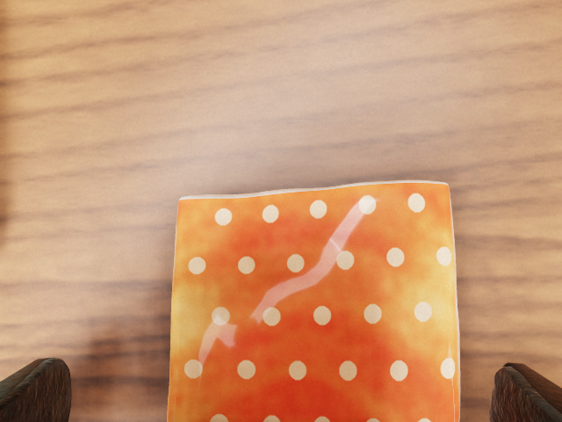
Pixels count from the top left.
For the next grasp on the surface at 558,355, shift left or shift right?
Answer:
right
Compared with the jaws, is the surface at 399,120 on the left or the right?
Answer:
right
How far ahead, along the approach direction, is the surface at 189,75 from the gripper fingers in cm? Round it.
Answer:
5 centimeters
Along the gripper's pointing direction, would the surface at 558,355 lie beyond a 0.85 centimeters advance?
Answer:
yes
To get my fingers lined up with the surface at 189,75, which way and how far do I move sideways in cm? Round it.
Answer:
left by 2 centimeters
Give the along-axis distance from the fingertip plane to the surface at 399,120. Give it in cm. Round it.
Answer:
4 centimeters
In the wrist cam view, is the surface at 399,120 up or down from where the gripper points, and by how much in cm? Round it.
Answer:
up by 4 centimeters
